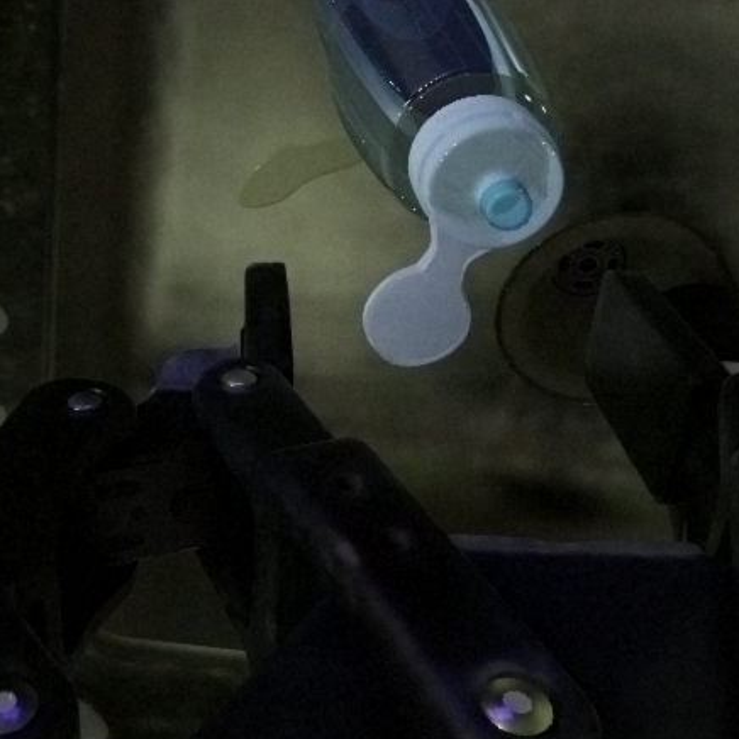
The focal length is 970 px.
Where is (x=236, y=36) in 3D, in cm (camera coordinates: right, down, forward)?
(-5.7, -14.5, 40.7)

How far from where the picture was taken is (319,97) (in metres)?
0.431

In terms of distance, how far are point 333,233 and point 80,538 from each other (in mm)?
370

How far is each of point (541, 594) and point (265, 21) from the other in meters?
0.357

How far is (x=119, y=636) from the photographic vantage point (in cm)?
43.7

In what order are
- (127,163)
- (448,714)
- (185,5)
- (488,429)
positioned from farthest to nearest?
(488,429) > (127,163) > (185,5) > (448,714)

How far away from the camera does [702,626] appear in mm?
96

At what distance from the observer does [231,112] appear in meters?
0.429

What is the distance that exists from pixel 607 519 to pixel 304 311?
20.8cm

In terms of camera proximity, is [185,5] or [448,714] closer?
[448,714]

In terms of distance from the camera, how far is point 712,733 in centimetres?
8.5

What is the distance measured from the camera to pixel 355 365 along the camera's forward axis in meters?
0.524

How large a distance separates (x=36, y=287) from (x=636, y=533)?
377mm

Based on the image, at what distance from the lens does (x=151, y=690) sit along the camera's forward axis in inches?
17.67

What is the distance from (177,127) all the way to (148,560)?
210 mm

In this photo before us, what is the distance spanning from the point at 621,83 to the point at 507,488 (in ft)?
0.757

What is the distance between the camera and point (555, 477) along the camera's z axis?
1.858ft

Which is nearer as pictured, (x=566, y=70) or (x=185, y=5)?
(x=185, y=5)

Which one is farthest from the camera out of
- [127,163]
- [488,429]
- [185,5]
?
[488,429]

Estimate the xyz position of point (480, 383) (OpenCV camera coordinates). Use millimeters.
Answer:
(59, 7, 540)

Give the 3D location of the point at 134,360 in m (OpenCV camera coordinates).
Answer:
(-0.123, -0.005, 0.502)

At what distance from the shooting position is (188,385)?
0.426ft

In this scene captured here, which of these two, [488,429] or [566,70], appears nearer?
[566,70]
